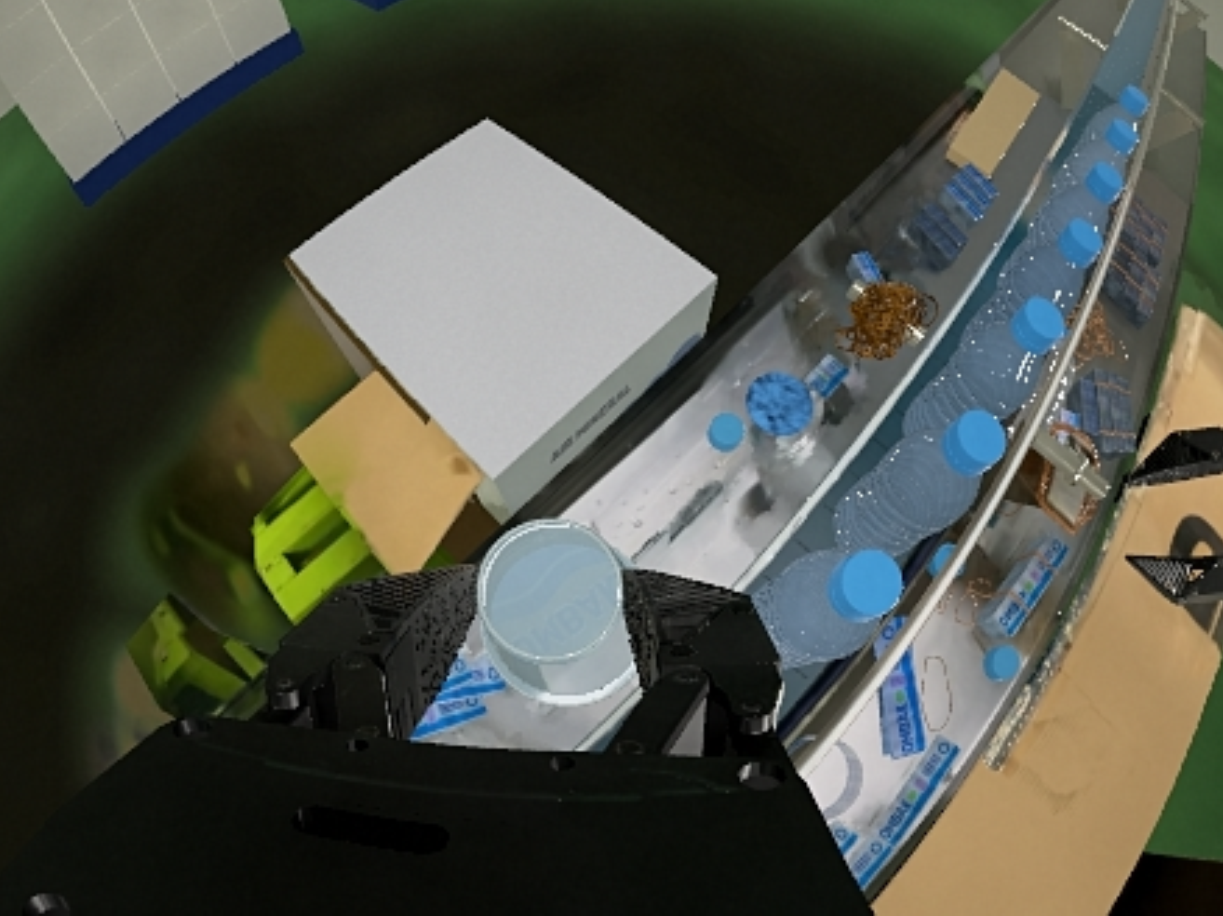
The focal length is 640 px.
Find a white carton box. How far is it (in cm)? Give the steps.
Location: (467, 275)
Edges: (309, 470), (605, 196)
Size in pixels = √((605 − 309)² + (470 − 196)²) = 403 px
True size ≈ 37.4 cm
Depth = focal length × true size / size in pixels = 640 × 37.4 / 403 = 59.4 cm
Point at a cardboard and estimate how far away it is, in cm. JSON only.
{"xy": [981, 132], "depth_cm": 78.9}
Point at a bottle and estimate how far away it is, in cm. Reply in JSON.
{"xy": [922, 492], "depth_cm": 33.7}
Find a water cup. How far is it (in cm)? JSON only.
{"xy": [526, 593], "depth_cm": 18.2}
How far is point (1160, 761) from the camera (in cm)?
49.7
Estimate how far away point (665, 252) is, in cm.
55.5
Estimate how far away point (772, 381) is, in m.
0.617
